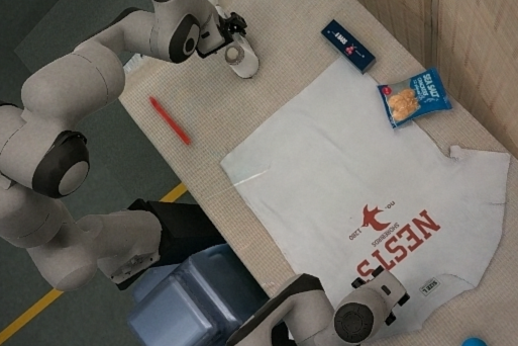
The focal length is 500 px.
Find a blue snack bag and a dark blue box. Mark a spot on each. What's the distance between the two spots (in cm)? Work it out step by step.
Blue snack bag: pixel (425, 86), depth: about 126.6 cm
Dark blue box: pixel (337, 38), depth: about 134.6 cm
Gap in the image plane: about 25.9 cm
Depth gap = 134.6 - 126.6 = 8.0 cm
Distance = sqrt(gap in the image plane^2 + depth gap^2) = sqrt(25.9^2 + 8.0^2) = 27.1 cm
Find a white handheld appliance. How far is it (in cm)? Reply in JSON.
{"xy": [244, 62], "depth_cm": 136.0}
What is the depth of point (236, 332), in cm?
82.9
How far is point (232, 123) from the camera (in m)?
1.429
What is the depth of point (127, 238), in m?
1.292
